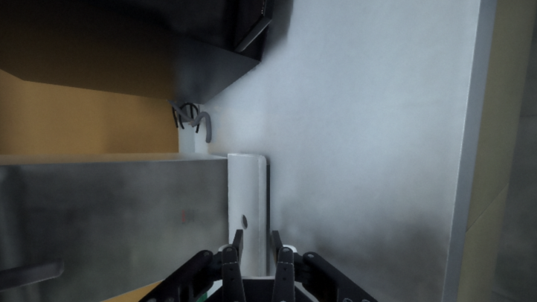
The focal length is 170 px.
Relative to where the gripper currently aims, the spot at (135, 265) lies 161 millimeters to the left and 55 millimeters down.
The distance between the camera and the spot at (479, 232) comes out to 238 millimeters.
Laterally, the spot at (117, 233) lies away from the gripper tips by 173 millimeters to the left.
